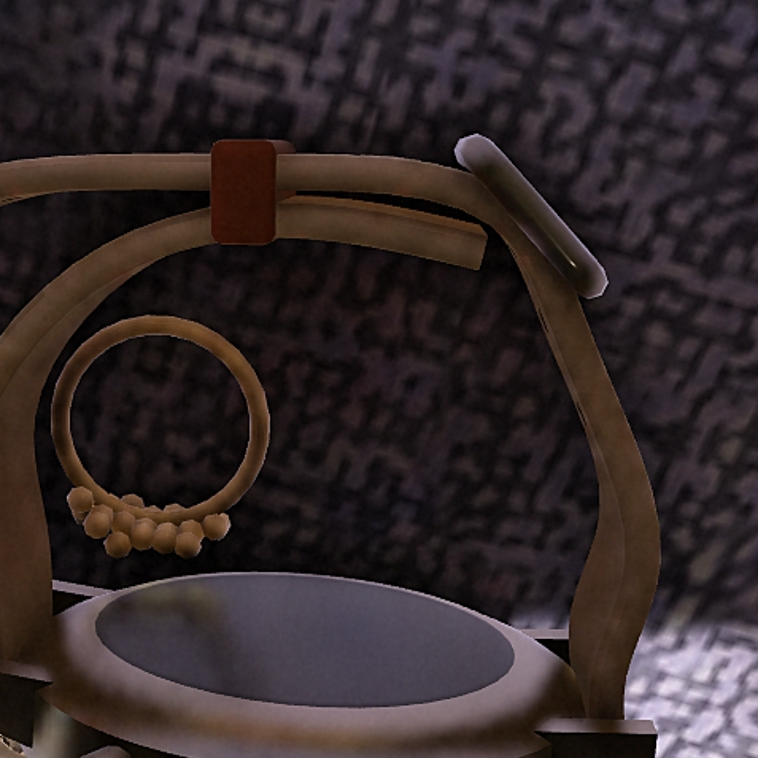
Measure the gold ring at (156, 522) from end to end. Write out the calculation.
Actual span ≈ 2.0 cm
Endpoints: (157, 551), (162, 316)
Span in the image = √((162 − 157)² + (551 − 316)²) = 235 px
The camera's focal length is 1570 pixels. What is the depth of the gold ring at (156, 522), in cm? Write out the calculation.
Distance = focal length × actual span ÷ span in the image = 1570 × 2.0 ÷ 235 = 13.4 cm
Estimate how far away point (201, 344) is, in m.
0.134
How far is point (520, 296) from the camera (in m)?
0.129
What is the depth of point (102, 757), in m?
0.105
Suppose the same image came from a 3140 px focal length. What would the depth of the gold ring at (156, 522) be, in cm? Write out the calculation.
Distance = focal length × actual span ÷ span in the image = 3140 × 2.0 ÷ 235 = 26.7 cm
